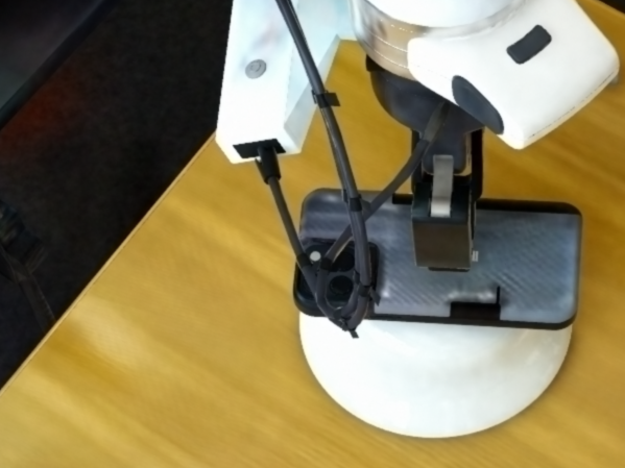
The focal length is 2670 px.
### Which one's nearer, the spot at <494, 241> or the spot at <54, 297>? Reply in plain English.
The spot at <494, 241> is nearer.

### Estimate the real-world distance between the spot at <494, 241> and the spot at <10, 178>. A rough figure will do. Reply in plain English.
roughly 4 feet

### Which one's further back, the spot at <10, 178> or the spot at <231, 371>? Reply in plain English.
The more distant is the spot at <10, 178>.

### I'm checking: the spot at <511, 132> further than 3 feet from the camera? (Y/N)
Y

